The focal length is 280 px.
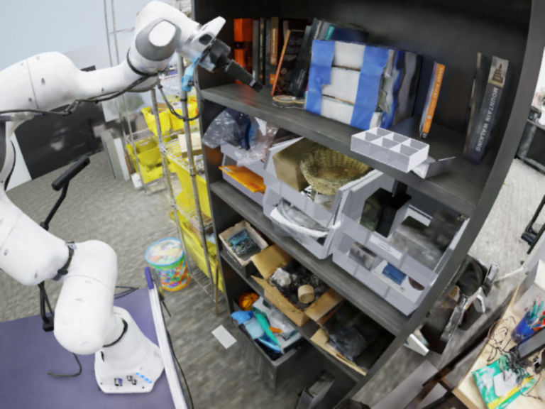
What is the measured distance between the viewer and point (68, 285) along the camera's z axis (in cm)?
39.4

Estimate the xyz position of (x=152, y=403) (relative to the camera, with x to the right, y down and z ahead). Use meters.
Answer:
(-0.317, 0.524, 0.550)

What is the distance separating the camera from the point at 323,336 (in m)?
0.872

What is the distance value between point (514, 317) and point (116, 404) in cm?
131.6

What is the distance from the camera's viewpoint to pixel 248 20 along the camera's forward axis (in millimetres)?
792

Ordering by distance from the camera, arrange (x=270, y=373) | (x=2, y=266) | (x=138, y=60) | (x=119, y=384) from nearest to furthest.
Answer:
(x=2, y=266) → (x=138, y=60) → (x=119, y=384) → (x=270, y=373)

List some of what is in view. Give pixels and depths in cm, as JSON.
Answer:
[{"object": "light grey bin", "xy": [311, 208], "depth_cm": 71.7}, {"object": "brown open cardboard box", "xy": [318, 307], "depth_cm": 94.7}, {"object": "mountain walking book", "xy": [497, 96], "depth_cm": 37.5}, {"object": "thin dark book", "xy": [473, 102], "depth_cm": 42.9}, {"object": "blue white striped block", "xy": [382, 88], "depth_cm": 51.6}]

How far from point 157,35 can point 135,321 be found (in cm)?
79.7

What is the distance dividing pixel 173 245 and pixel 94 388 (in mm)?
1459

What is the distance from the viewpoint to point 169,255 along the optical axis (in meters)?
1.885

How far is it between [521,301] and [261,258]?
3.422ft

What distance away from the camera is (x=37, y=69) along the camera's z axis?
0.300m

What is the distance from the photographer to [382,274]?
0.670 meters

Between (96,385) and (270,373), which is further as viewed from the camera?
(270,373)

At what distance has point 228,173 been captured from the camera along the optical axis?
1023 mm

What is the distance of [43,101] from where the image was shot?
332 millimetres

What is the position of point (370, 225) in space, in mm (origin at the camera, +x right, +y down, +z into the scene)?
(251, 54, 683)

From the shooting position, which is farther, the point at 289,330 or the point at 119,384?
the point at 289,330
